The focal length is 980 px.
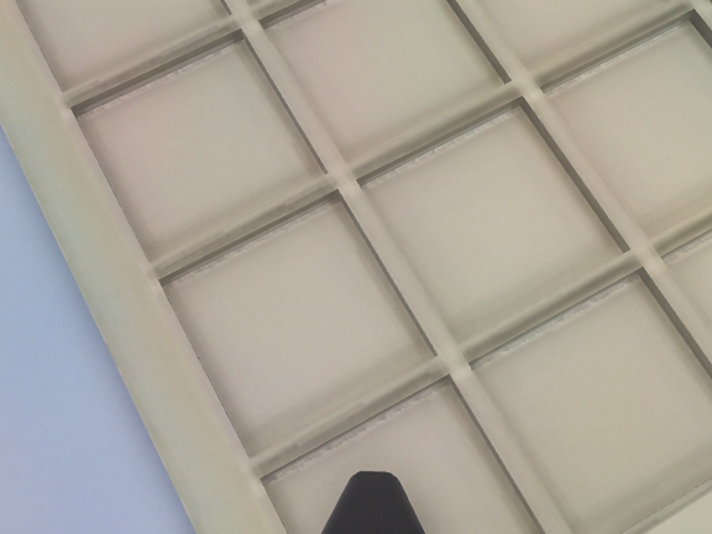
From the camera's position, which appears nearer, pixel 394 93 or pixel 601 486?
pixel 601 486

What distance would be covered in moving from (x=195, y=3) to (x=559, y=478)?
0.280 ft

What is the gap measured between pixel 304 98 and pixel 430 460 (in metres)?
0.052

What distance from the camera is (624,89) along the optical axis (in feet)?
0.456

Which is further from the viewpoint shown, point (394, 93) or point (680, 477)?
point (394, 93)

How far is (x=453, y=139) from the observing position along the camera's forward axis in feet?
0.449

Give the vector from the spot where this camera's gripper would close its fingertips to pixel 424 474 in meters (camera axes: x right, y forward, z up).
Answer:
(0.006, 0.012, 0.002)

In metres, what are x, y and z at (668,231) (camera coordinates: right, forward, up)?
(0.041, 0.128, 0.005)

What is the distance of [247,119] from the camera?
13.9 centimetres

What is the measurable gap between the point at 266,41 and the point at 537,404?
6.3cm

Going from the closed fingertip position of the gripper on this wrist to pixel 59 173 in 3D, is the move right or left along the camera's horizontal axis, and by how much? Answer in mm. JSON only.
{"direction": "left", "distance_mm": 42}

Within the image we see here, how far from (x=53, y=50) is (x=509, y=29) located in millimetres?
66

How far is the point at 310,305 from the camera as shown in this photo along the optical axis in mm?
129

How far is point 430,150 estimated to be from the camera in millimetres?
136

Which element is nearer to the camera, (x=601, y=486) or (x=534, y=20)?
(x=601, y=486)

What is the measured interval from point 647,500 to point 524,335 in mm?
25

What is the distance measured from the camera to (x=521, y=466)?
0.118m

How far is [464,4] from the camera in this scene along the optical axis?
142 mm

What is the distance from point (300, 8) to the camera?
144mm

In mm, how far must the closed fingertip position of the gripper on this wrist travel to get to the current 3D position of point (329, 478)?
14

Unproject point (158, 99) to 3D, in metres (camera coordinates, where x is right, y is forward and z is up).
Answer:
(-0.028, 0.140, 0.024)

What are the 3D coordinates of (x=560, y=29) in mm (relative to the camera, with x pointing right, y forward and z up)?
(30, 143, 35)

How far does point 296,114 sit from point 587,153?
0.041 meters

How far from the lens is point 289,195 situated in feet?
0.431
